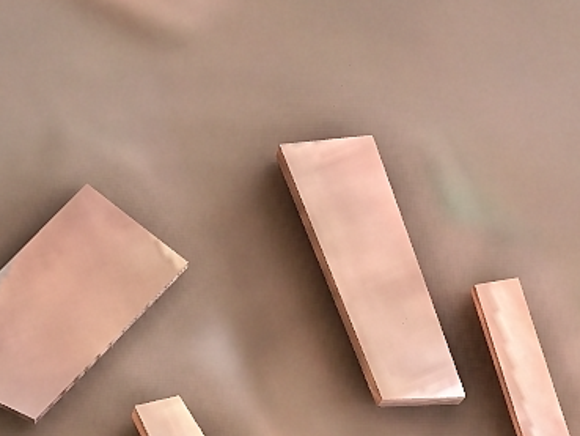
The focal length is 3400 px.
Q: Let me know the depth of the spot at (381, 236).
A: Approx. 50.8 cm.
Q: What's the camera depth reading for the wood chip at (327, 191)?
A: Approx. 50.9 cm.
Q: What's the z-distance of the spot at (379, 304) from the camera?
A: Approx. 50.6 cm.
